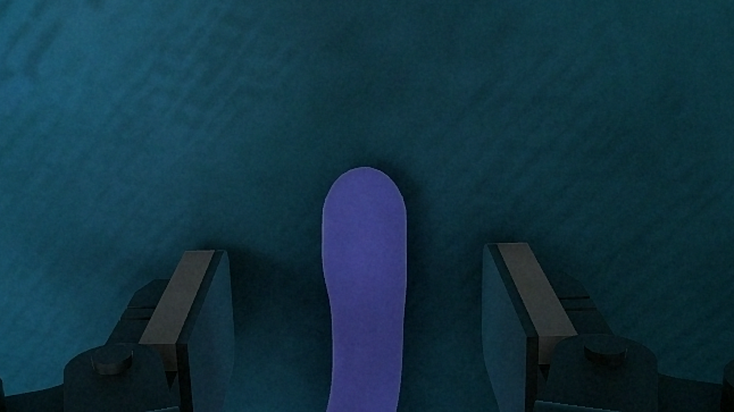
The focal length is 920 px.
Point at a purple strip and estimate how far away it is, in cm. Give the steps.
Pixel: (373, 366)
Endpoints: (327, 289), (405, 289)
Span in the image = 405 - 327 = 78 px
Real span ≈ 1.3 cm
Distance from the camera = focal length · real span / span in the image = 920 · 1.3 / 78 = 15.3 cm
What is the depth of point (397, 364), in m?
0.157
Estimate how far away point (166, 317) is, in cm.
12.9
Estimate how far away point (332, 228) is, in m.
0.140
